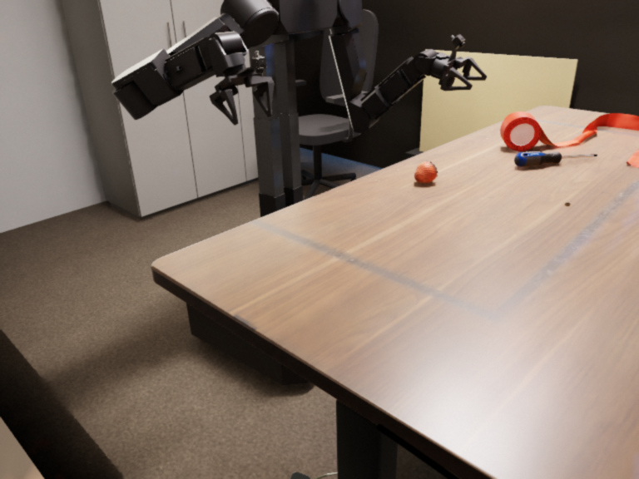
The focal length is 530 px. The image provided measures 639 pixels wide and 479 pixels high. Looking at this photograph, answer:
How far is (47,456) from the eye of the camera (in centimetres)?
159.1

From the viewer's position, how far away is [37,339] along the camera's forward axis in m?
2.128

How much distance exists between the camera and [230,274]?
800 mm

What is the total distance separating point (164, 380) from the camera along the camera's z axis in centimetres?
188.6

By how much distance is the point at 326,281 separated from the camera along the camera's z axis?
2.538 feet

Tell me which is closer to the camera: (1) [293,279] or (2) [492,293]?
(2) [492,293]

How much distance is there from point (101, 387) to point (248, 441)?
0.607 meters

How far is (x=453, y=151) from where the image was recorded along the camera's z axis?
1.333 metres

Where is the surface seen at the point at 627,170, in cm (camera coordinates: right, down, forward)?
(68.4, -15.4, 117.2)

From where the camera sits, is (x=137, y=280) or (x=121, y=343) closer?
(x=121, y=343)

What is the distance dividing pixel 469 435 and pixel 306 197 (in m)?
2.716

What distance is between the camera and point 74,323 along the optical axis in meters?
2.221

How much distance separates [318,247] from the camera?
0.874m

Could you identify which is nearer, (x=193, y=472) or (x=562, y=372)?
(x=562, y=372)

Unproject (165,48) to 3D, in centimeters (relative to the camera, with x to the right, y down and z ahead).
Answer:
(-85.2, -106.0, 293.1)

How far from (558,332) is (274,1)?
117.6 cm

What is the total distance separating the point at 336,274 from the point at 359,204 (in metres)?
0.277
